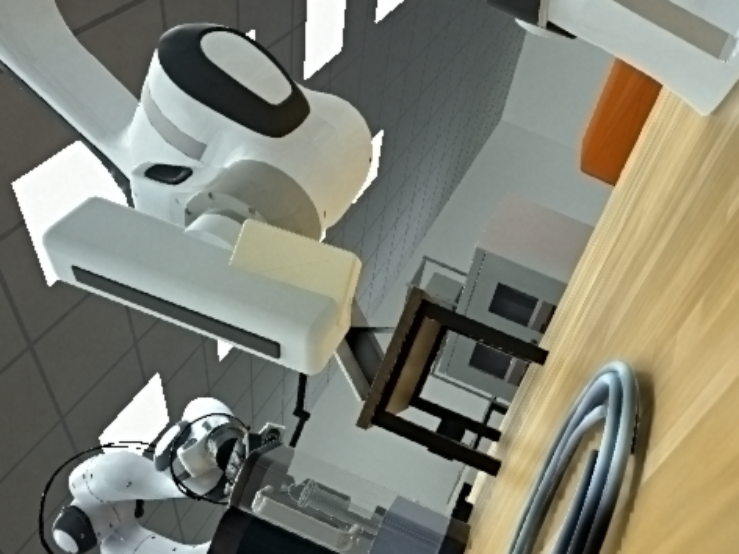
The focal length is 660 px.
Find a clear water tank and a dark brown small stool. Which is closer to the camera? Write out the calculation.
Clear water tank: at (390, 521), depth: about 84.2 cm
Dark brown small stool: at (428, 326), depth: about 104.7 cm
Comparison: 84.2 < 104.7
Closer to the camera: clear water tank
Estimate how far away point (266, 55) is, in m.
0.502
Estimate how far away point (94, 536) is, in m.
1.495
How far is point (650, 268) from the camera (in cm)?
35.1
